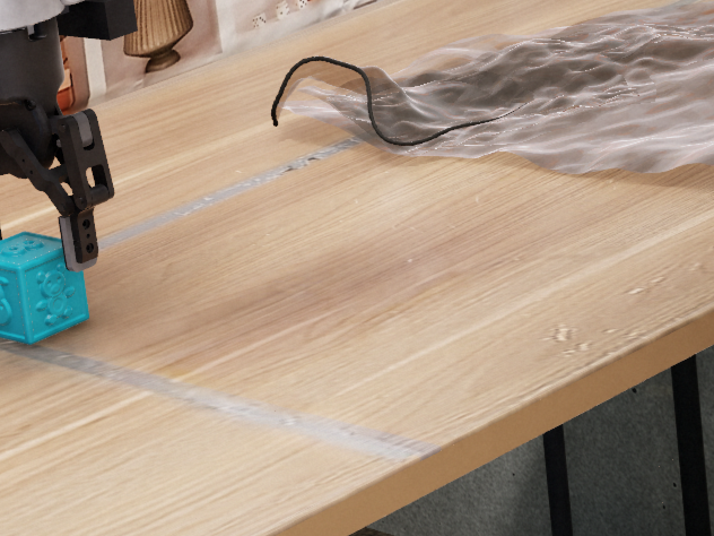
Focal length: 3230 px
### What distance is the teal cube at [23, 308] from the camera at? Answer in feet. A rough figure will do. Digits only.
7

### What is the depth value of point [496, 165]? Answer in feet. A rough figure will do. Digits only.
8

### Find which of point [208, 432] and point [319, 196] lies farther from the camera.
point [319, 196]

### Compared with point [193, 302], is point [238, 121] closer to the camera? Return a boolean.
false

